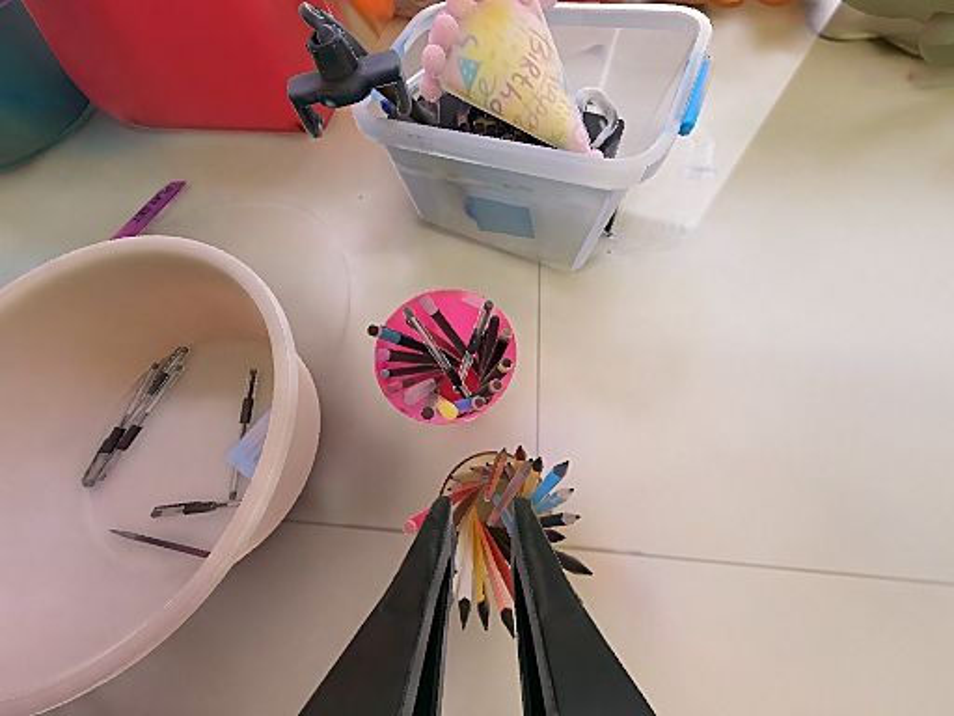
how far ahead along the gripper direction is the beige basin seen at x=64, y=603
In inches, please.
2.8 in
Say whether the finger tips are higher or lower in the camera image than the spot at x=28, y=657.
higher
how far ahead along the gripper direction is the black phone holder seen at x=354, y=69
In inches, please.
8.5 in
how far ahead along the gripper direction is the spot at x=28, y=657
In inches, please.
1.1 in
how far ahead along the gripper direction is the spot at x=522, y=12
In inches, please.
13.9 in
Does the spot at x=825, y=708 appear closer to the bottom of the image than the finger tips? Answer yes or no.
yes
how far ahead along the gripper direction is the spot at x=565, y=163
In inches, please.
9.8 in
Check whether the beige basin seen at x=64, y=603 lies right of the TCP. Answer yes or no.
no
